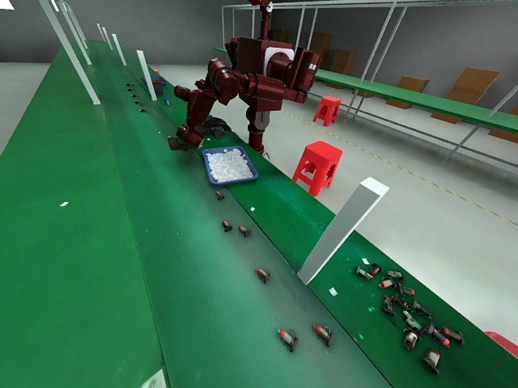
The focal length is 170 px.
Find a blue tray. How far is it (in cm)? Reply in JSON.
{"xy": [241, 149], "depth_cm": 106.4}
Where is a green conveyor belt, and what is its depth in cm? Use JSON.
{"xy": [194, 306], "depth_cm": 46.5}
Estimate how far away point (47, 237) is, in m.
0.560
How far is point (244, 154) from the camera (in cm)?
101.3
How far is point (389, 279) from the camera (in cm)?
55.7
